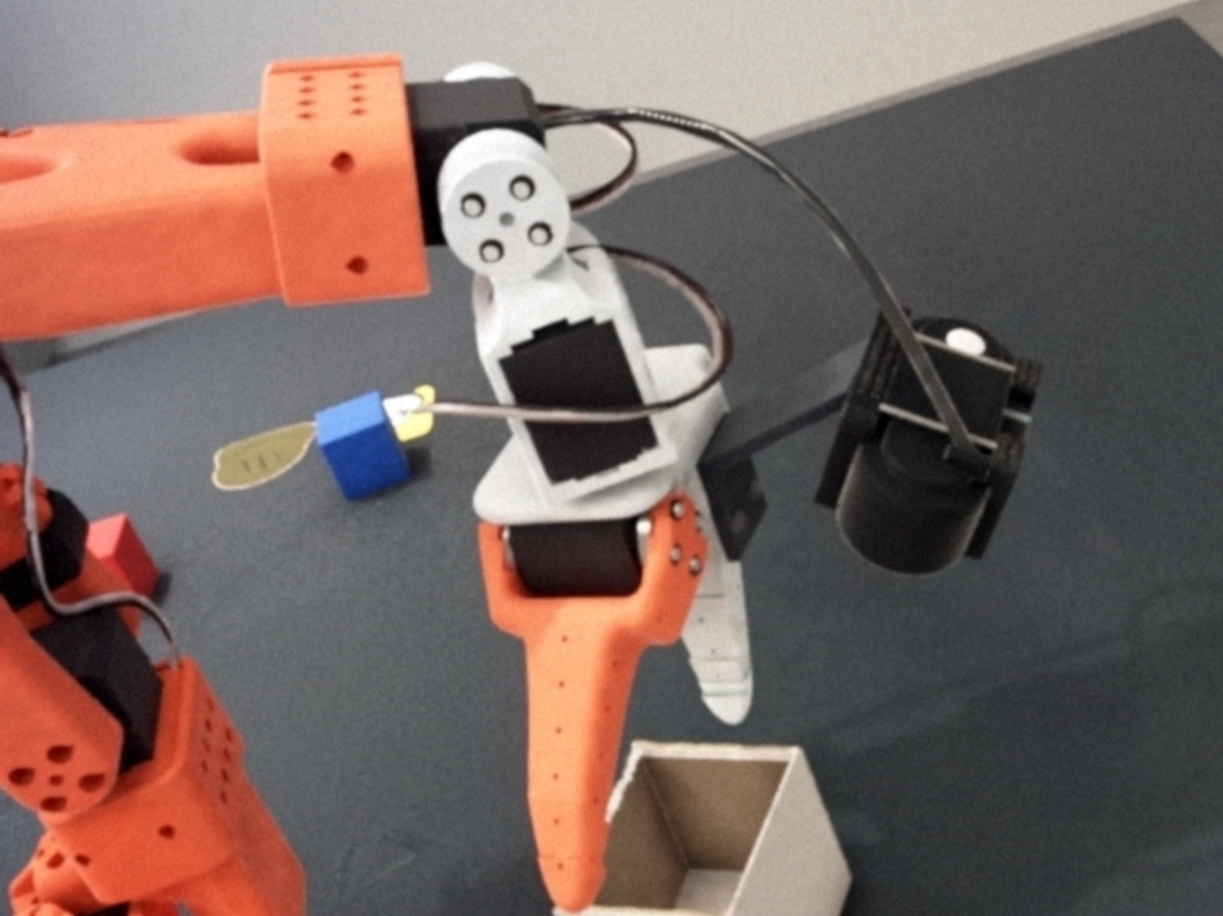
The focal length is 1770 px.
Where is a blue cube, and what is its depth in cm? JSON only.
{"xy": [344, 444], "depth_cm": 72.3}
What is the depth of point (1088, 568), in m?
0.567
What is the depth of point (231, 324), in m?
0.930
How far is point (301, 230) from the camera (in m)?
0.339
